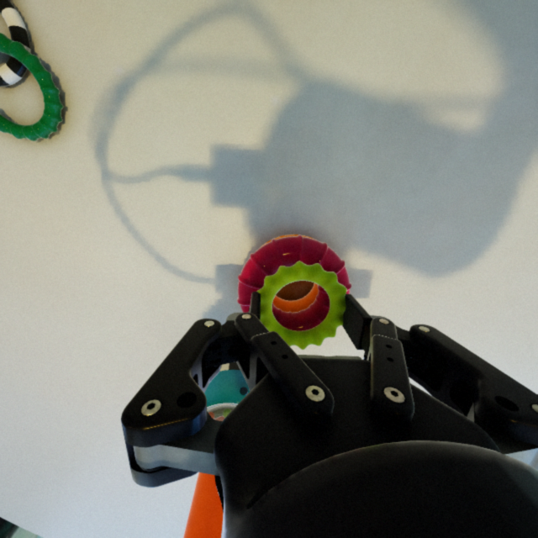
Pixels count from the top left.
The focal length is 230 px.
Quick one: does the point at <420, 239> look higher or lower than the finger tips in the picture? Higher
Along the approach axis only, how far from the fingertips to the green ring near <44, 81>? 4.5 cm
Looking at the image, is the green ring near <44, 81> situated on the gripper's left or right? Left
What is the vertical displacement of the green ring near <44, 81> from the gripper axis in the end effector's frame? Up by 15.3 cm
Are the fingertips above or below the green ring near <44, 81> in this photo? Below
